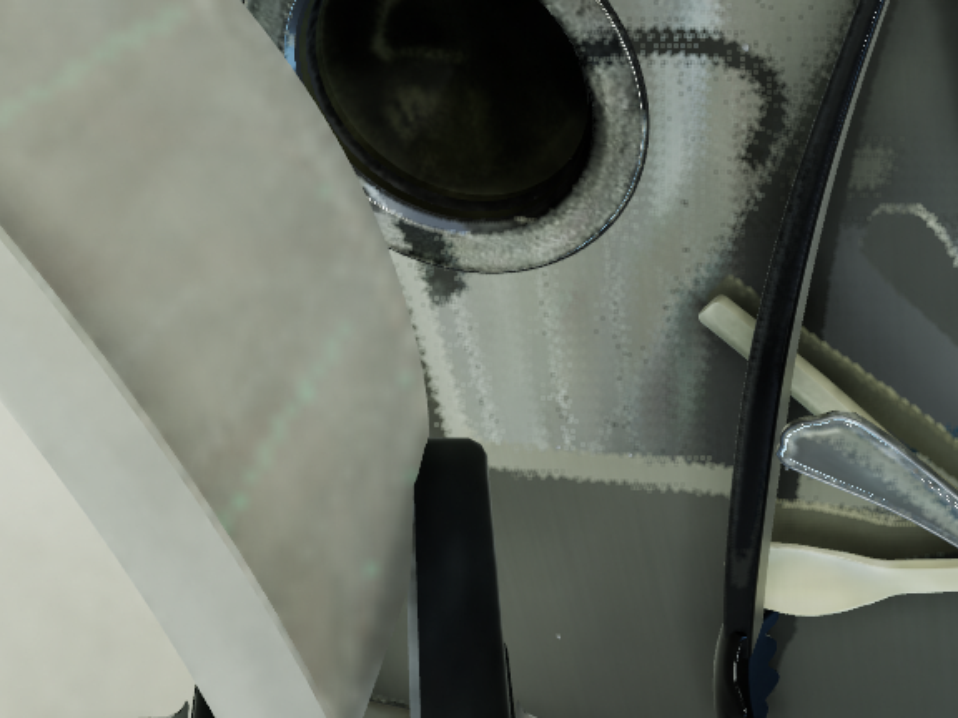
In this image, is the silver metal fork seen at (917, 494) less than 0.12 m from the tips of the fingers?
Nope.
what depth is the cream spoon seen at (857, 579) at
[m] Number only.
0.420
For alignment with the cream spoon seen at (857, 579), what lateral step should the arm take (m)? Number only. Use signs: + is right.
+0.147
